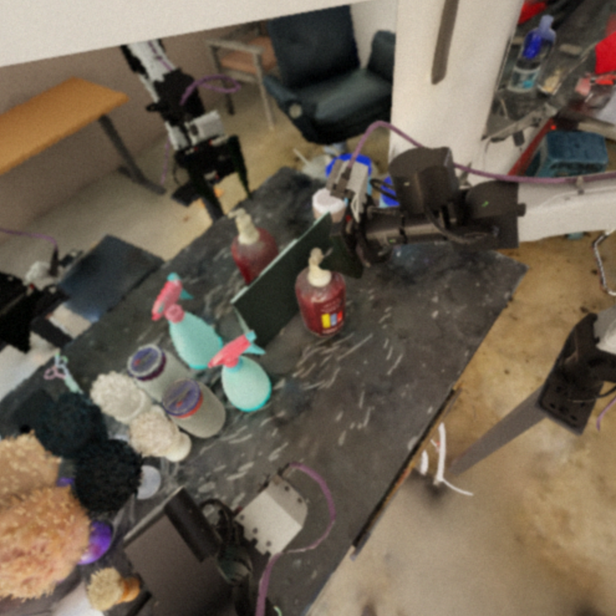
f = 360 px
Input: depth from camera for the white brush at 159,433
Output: 57.0 cm
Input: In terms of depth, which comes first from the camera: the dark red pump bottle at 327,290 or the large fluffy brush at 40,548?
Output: The large fluffy brush
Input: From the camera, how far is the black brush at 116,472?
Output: 53.1 cm
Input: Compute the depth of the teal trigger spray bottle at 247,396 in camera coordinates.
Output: 66.6 cm
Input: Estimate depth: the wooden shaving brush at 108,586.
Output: 52.3 cm
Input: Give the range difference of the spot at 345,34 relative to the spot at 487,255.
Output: -30.9 cm
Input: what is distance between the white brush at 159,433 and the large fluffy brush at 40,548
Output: 18.4 cm
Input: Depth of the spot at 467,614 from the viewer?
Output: 130.5 cm
